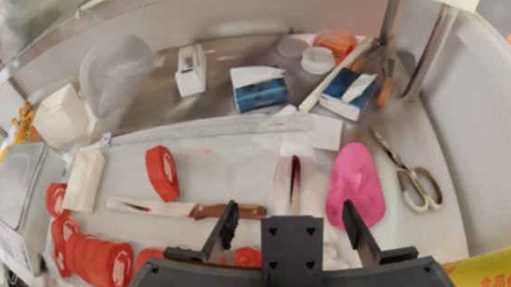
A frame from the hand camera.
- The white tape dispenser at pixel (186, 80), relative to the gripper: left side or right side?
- Relative to my fingers, the white tape dispenser at pixel (186, 80) is on my left.
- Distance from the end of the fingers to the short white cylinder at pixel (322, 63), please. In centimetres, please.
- Distance from the claw tips to the short white cylinder at pixel (322, 63) is estimated at 39.6 centimetres.
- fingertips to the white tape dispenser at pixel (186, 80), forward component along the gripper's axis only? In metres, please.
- The gripper's remaining advance to be level with the white tape dispenser at pixel (186, 80) is 0.309 metres.
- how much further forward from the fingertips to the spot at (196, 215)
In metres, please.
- The gripper's remaining advance to be level with the spot at (196, 215) is 0.108 metres.
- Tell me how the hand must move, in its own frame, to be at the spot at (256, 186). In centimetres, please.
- The TCP reaches the spot at (256, 186) after a tool-frame translation of 5.6 centimetres left, 5.4 centimetres down and 16.3 centimetres forward.
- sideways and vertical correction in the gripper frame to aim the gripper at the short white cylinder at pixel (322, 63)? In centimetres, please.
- In the gripper frame, pointing the fingers straight at the short white cylinder at pixel (322, 63) calls for a shift of 7.7 centimetres right and 16.3 centimetres up.
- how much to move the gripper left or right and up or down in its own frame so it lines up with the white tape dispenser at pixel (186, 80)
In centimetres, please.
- The alignment correction needed for the white tape dispenser at pixel (186, 80) in the end effector's frame is 23.5 centimetres left and 13.2 centimetres up.
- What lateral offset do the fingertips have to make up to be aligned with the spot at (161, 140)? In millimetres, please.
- The left/right displacement of the spot at (161, 140) relative to the tool tip is 270 millimetres left.
